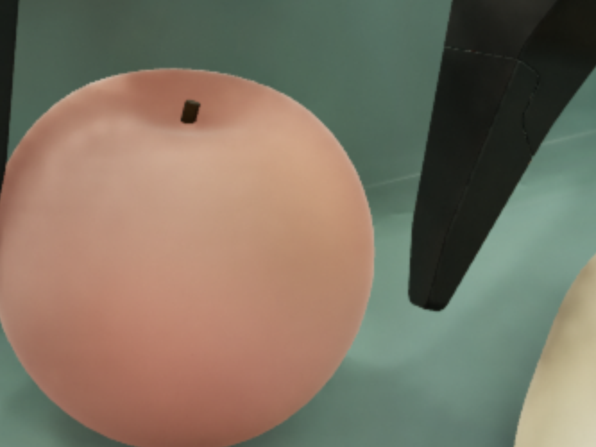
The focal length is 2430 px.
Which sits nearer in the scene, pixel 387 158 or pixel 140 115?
pixel 140 115

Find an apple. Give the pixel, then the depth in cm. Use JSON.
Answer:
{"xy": [161, 253], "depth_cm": 41.7}

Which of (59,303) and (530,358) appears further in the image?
(530,358)

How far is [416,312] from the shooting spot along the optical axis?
20.32 inches

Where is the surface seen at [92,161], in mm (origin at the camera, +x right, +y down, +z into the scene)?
(-36, -11, 423)

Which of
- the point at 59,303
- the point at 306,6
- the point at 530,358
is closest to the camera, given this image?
the point at 59,303

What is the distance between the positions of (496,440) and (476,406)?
0.013 metres

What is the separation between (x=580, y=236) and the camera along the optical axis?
556mm

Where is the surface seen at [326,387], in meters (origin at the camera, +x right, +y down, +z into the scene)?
(0.006, 0.033, 0.484)

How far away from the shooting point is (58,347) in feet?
1.406

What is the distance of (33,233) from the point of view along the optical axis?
426 millimetres

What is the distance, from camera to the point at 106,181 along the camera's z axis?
42.0cm

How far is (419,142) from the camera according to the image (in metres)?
0.582

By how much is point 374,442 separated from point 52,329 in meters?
0.074

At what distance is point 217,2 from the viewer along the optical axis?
53.0cm

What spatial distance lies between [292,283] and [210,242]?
0.69 inches

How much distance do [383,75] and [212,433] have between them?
0.500 feet

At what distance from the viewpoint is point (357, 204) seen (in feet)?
1.447
